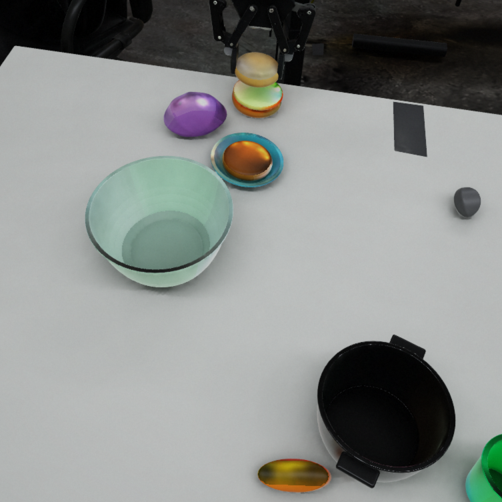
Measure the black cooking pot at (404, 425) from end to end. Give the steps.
Physical size ≈ 12.3 cm
Edge pixels: (322, 439), (441, 380)
Size in the image = sqrt((441 - 322)^2 + (439 - 380)^2) = 133 px
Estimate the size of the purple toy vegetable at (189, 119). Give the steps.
Physical size ≈ 7.3 cm
Edge pixels: (176, 133), (212, 96)
Size in the image = sqrt((212 - 176)^2 + (133 - 96)^2) = 52 px
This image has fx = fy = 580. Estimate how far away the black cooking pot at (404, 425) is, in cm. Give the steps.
Distance = focal length * physical size / size in the image = 580 * 12.3 / 133 = 53.6 cm
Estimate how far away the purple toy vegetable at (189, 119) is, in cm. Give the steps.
Distance = focal length * physical size / size in the image = 580 * 7.3 / 52 = 81.4 cm
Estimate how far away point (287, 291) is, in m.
0.67
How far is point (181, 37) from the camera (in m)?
2.26
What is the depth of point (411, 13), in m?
2.44
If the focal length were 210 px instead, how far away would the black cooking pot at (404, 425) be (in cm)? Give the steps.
Distance = focal length * physical size / size in the image = 210 * 12.3 / 133 = 19.4 cm
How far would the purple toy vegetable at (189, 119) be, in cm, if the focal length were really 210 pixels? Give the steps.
Distance = focal length * physical size / size in the image = 210 * 7.3 / 52 = 29.5 cm
